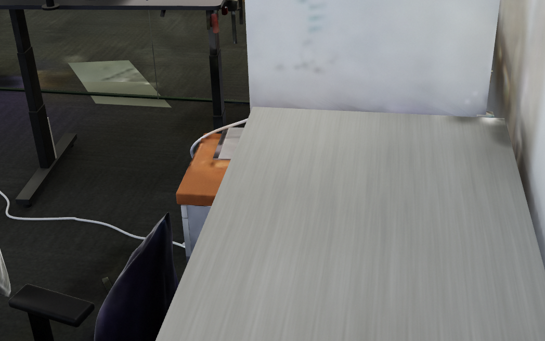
Question: In terms of distance from the camera, does the white cable at pixel <7, 200> exceed the point at <157, 7>? Write 1 for yes and 0 for no.
Answer: 1

Question: I'd like to know which is nearer the camera: the point at <39, 99> or the point at <244, 108>.
Answer: point at <39, 99>

Question: Which is nearer in depth, the point at <394, 265> or the point at <261, 15>?
Answer: point at <394, 265>

Question: Which is nearer to the camera, would you say: the point at <543, 323> or the point at <433, 102>?
Answer: point at <543, 323>

Question: The white cable at pixel <7, 200> and the point at <157, 7>: distance? (Unit: centimeters) A rough figure will do. Leave out the unit.
Answer: 118

Question: Can you estimate how far the point at <244, 108> is from the point at <433, 102>? (Unit: centimeters) A rough figure will do. Leave out the unit.
Answer: 185

Question: Give the 3D distance separating the point at <261, 15> and the point at <394, 265>. (Unit: centimeters) A rough figure will do. Leave out the unit.
Answer: 89

